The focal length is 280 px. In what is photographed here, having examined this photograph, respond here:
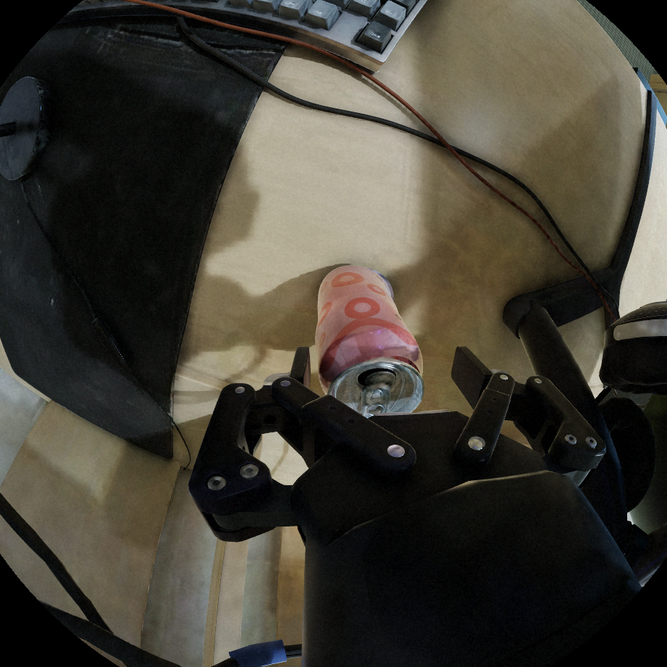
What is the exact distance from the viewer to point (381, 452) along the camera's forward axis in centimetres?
7.2

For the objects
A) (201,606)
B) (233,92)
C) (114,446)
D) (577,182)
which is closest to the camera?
(233,92)

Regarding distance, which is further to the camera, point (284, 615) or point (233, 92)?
point (284, 615)

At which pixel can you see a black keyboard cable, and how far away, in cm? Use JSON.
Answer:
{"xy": [195, 40], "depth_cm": 10.3}

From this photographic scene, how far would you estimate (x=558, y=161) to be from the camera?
0.165m

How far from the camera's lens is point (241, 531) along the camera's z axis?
68 mm

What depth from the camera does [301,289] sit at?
0.793ft

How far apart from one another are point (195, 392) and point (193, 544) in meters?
0.302

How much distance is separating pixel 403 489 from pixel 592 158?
337 millimetres

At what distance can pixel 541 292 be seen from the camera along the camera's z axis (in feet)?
0.774

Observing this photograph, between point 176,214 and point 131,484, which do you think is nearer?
point 176,214

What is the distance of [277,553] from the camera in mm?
388

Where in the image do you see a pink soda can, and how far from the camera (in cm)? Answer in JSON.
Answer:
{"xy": [372, 368], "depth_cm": 14.2}

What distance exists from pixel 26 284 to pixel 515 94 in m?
0.569

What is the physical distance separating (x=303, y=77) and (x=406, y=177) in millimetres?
111

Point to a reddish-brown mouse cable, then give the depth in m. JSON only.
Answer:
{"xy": [332, 55], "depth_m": 0.123}

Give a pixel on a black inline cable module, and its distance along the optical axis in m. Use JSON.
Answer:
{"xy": [118, 350], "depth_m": 0.241}

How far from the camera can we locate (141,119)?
14.1 cm

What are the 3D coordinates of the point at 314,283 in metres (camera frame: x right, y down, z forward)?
(-0.016, -0.043, 0.239)

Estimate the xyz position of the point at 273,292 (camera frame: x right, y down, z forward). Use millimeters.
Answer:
(-53, -36, 243)

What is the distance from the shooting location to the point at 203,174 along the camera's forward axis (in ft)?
0.581
